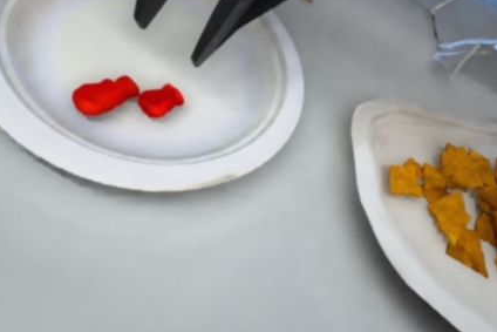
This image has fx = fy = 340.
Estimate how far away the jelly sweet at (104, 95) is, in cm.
14.0
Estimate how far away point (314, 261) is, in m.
0.148
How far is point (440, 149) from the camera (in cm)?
21.3
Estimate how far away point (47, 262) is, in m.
0.113
